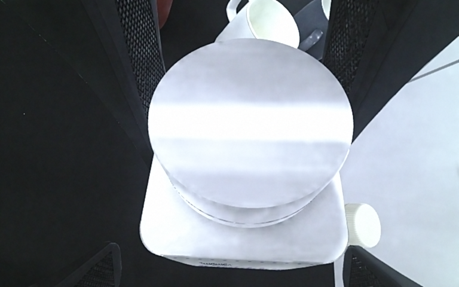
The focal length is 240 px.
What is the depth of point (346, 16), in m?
0.069
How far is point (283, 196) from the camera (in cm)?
3.9
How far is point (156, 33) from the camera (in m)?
0.081
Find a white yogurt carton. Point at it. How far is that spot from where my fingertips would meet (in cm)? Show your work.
Where the fingertips would meet: at (233, 259), depth ≈ 11.1 cm
White yogurt carton: at (261, 205), depth ≈ 3.9 cm
Ahead = object depth - fingertip depth = 3.9 - 11.1 = -7.2 cm
Right of the fingertips ≈ 0.3 cm
Down from the fingertips ≈ -4.3 cm
Distance = sqrt(ahead^2 + right^2 + down^2) = sqrt((-7.2)^2 + 0.3^2 + (-4.3)^2) = 8.4 cm
